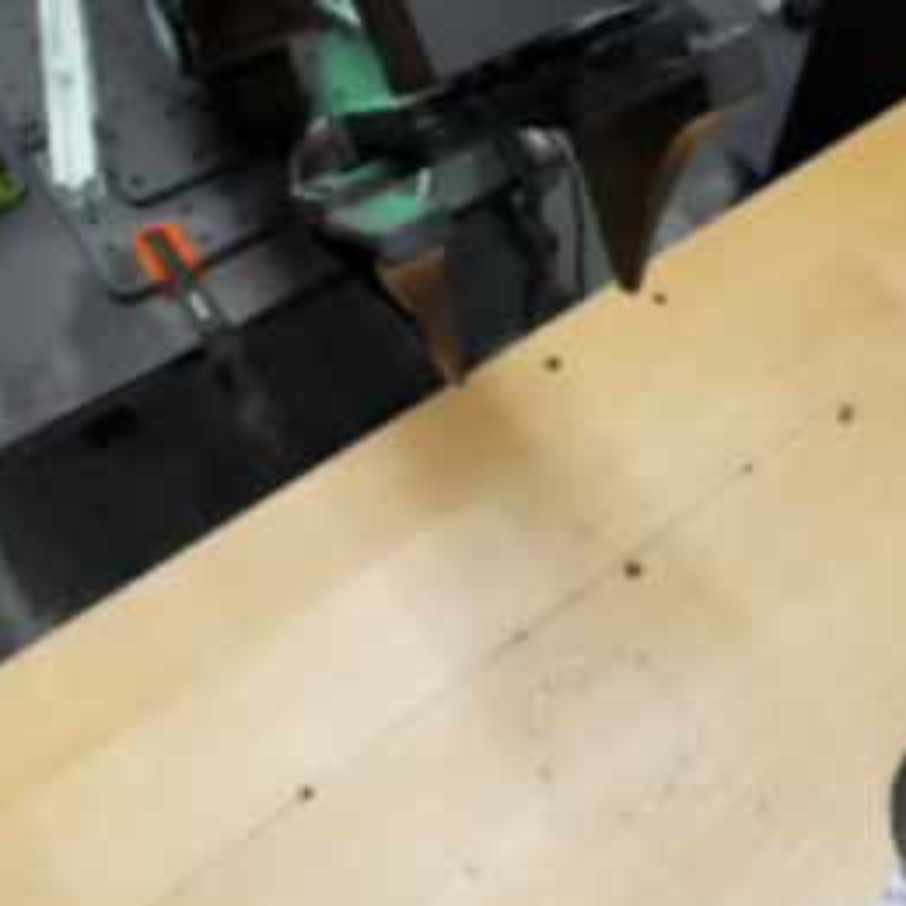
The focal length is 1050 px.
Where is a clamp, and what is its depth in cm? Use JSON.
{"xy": [169, 246], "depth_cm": 61.7}
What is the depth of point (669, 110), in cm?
31.1
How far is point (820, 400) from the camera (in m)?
0.617
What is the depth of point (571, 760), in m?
0.517
